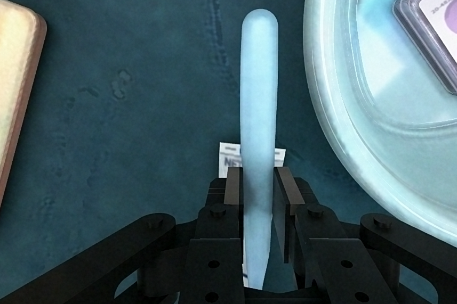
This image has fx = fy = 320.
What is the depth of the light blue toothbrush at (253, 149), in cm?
13.6
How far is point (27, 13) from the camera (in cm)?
22.7
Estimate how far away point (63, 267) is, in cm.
7.3
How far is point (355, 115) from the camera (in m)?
0.239
